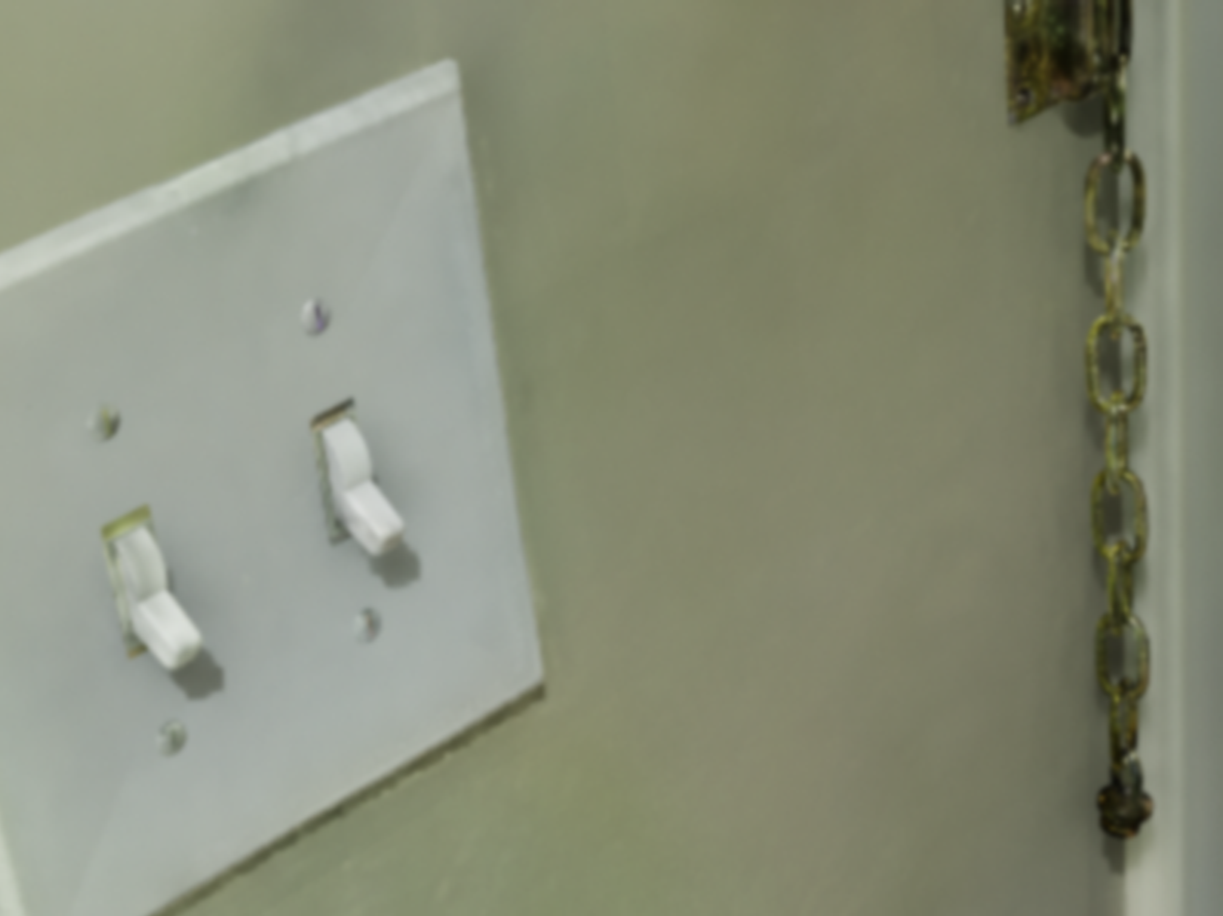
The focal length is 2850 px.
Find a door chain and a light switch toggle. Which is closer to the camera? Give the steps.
Door chain: at (1120, 816), depth ≈ 68.1 cm
Light switch toggle: at (382, 530), depth ≈ 49.7 cm
Comparison: 49.7 < 68.1
Answer: light switch toggle
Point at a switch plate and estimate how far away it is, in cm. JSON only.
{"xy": [232, 355], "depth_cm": 47.7}
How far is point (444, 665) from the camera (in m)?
0.53
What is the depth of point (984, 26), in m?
0.58
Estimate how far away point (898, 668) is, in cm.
63.4
